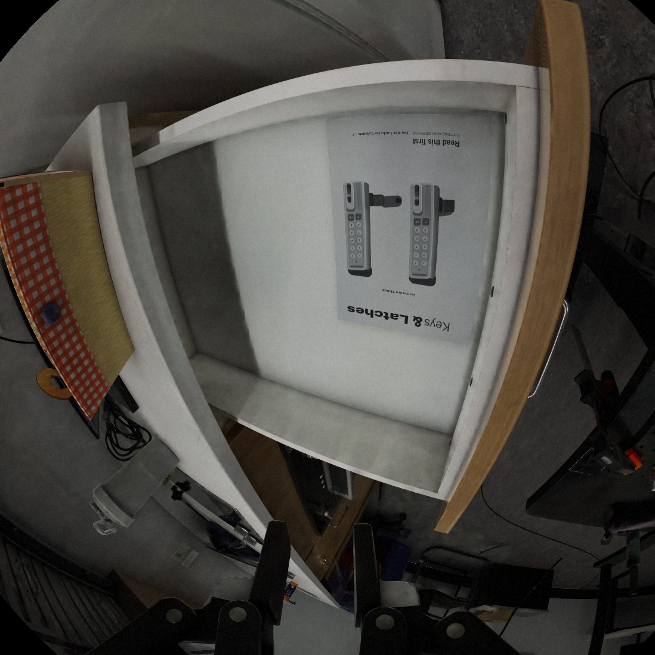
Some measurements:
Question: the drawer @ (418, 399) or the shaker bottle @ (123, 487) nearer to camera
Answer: The drawer is nearer the lens.

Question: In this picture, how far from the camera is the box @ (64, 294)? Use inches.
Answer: Roughly 7.9 in.

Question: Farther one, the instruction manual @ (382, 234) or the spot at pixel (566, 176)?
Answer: I think the instruction manual @ (382, 234).

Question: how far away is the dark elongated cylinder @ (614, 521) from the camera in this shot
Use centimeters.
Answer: 21.6 cm from the camera.

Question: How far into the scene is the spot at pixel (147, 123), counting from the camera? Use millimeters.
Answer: Maybe 223 mm.

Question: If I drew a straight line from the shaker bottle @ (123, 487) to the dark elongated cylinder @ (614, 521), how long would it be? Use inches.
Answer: It comes to 32.5 in.

